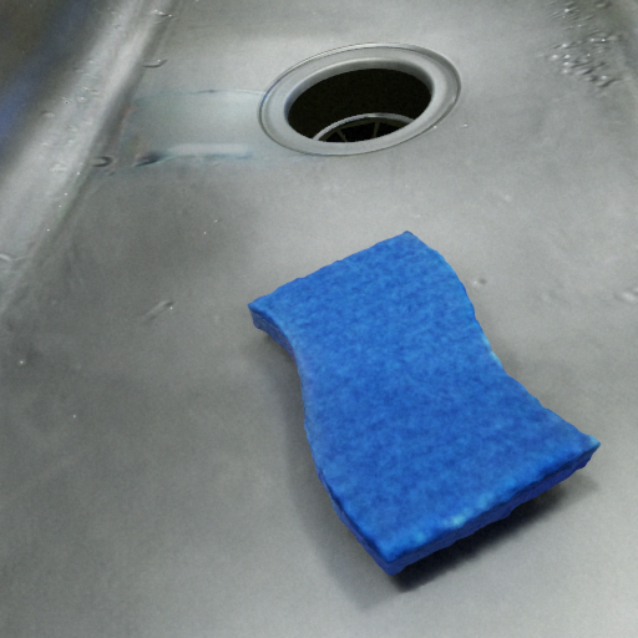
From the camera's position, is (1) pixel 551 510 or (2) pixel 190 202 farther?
(2) pixel 190 202

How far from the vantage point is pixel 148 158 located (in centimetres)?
34.6

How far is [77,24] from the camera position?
1.343 feet

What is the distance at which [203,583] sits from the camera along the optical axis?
0.186 metres

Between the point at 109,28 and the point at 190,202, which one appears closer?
the point at 190,202

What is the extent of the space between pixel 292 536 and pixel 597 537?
0.090 meters

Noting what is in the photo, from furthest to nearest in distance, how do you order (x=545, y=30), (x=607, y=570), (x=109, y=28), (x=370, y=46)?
(x=109, y=28)
(x=370, y=46)
(x=545, y=30)
(x=607, y=570)

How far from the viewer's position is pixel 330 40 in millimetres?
412

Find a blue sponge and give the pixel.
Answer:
(379, 410)

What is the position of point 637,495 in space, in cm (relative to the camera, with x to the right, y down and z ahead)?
(9.4, 5.2, 18.2)

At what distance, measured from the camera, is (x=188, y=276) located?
0.280 m

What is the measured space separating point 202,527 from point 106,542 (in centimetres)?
3.2

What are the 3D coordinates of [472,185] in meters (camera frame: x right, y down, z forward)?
(0.073, -0.063, 0.289)

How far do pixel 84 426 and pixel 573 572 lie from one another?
174 millimetres

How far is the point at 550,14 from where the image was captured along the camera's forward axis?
37.0 centimetres

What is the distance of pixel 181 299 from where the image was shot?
271mm

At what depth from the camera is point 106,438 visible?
0.228 m

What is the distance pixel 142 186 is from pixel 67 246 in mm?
53
